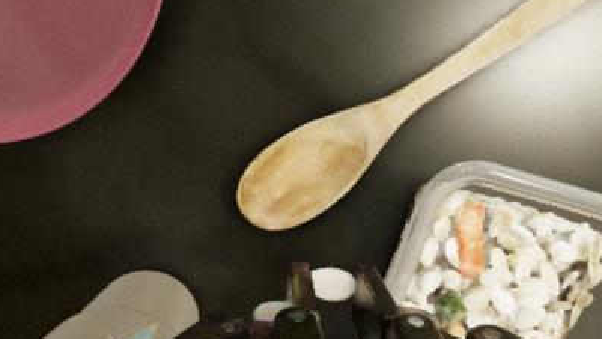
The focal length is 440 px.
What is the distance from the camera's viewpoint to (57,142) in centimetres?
23.0

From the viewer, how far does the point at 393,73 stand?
23.6 centimetres

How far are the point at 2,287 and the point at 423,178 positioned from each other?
9.68 inches

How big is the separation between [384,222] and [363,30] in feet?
0.342

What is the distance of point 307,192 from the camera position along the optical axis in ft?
0.775

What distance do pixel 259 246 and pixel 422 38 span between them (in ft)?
0.465

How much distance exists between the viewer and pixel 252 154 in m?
0.239

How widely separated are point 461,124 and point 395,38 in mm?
59

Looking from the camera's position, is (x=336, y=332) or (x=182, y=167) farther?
(x=336, y=332)

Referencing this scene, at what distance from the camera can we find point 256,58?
0.229 m

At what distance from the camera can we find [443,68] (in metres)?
0.230

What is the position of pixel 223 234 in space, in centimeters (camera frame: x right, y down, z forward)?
(-4.4, 3.6, 24.7)

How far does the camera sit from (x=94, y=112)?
0.749 feet

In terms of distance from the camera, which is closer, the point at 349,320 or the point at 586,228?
the point at 586,228

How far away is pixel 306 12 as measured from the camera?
227 mm

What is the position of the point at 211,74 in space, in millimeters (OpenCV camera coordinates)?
(-47, -49, 229)

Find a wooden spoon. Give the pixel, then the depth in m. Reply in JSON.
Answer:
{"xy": [294, 187], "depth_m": 0.236}

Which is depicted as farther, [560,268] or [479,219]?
[560,268]
